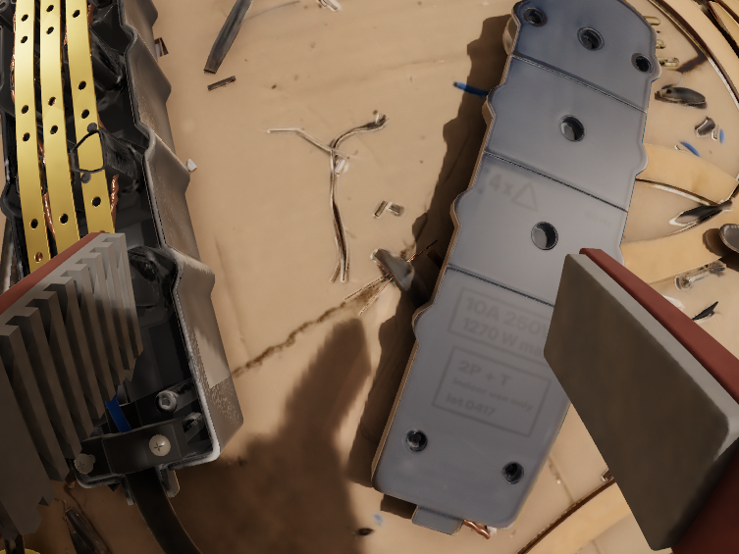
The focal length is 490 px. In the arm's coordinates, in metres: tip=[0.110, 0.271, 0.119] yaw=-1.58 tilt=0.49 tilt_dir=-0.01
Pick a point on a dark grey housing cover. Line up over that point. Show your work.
Dark grey housing cover: pixel (469, 335)
Where the gripper would land: (341, 306)
Error right in the picture: about 0.034 m
Error up in the picture: about -0.008 m
Picture right, in the arm's axes = (cos(yaw), sin(yaw)) = (cos(-1.58), sin(-1.58)) = (-0.009, -1.000)
Picture up, in the arm's axes = (-sin(yaw), cos(yaw)) = (1.000, -0.009)
Move = error right * picture right + error up * picture up = 0.034 * (-0.009, -1.000) + (-0.008) * (1.000, -0.009) = (-0.008, -0.034) m
Target = tip + move = (0.110, 0.271) + (-0.008, -0.034) = (0.102, 0.237) m
Length of the move = sqrt((-0.008)^2 + (-0.034)^2) = 0.035 m
Lined up to begin with (within 0.02 m)? 0.035 >= 0.02, so no
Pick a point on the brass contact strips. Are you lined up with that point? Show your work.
Brass contact strips: pixel (26, 0)
Where the gripper would land: (341, 306)
Error right in the picture: about -0.101 m
Error up in the picture: about 0.089 m
Picture right, in the arm's axes = (cos(yaw), sin(yaw)) = (cos(-1.58), sin(-1.58)) = (-0.009, -1.000)
Picture up, in the arm's axes = (-sin(yaw), cos(yaw)) = (1.000, -0.009)
Move = error right * picture right + error up * picture up = -0.101 * (-0.009, -1.000) + 0.089 * (1.000, -0.009) = (0.090, 0.100) m
Target = tip + move = (0.110, 0.271) + (0.090, 0.100) = (0.200, 0.371) m
Length of the move = sqrt(0.090^2 + 0.100^2) = 0.135 m
Lined up (within 0.02 m)? 0.135 >= 0.02, so no
